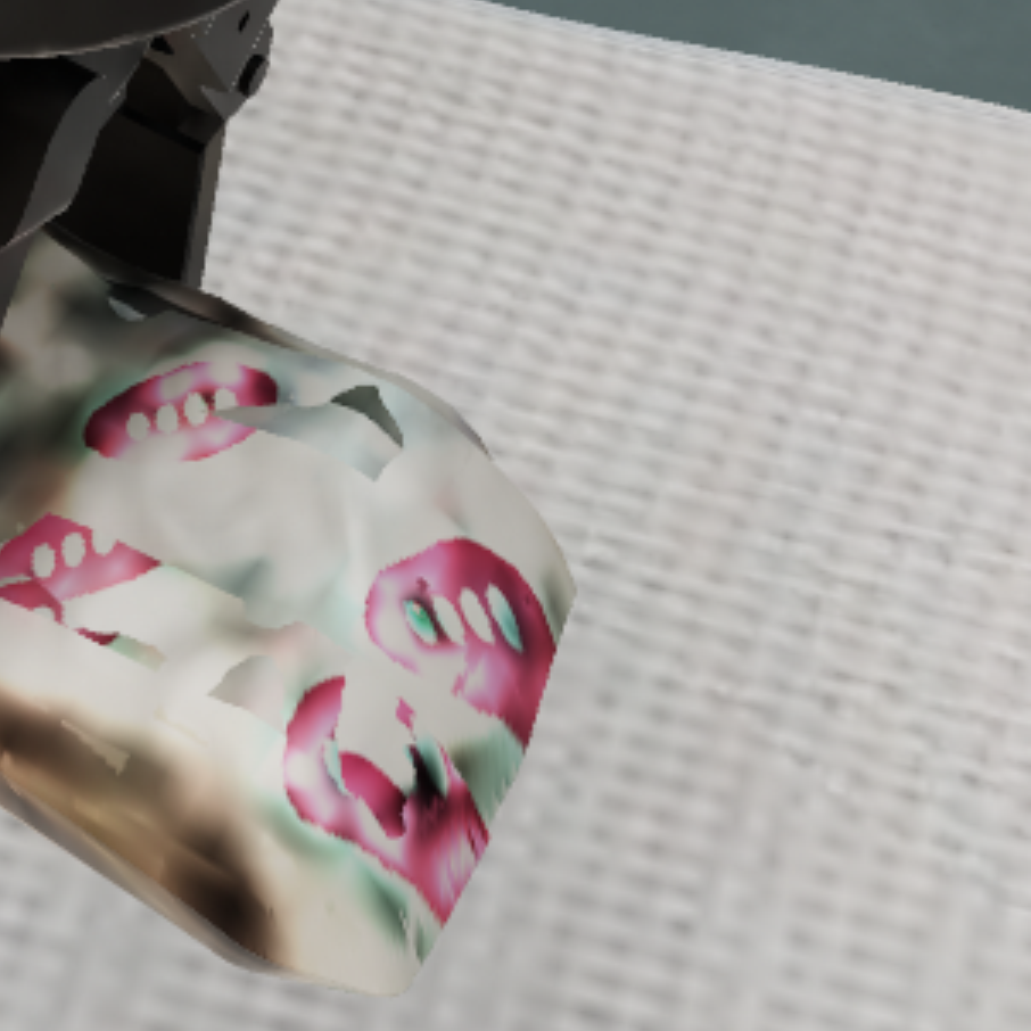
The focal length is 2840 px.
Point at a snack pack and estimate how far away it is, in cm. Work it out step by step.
Pixel: (165, 698)
Endpoints: (83, 863), (359, 362)
Apparent size = √((359 − 83)² + (863 − 362)²) = 572 px
Physical size ≈ 6.2 cm
Depth = focal length × physical size / apparent size = 2840 × 6.2 / 572 = 30.8 cm
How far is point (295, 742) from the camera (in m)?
0.284
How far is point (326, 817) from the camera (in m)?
0.283
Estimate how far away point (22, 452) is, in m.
0.312
